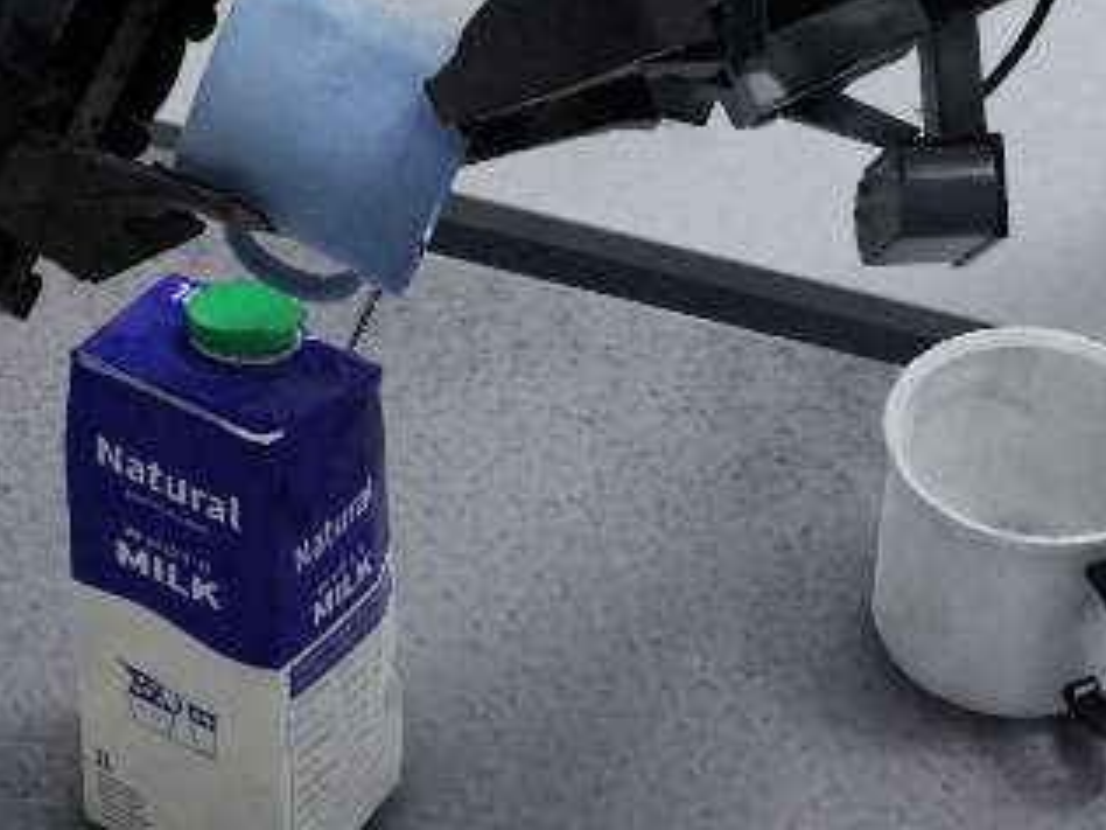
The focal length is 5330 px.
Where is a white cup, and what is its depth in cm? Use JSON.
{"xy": [1027, 604], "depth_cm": 164.3}
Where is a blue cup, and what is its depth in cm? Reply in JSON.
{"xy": [327, 89], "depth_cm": 137.7}
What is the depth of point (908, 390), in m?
1.671
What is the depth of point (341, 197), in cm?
138.0
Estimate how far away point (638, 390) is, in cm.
178.7
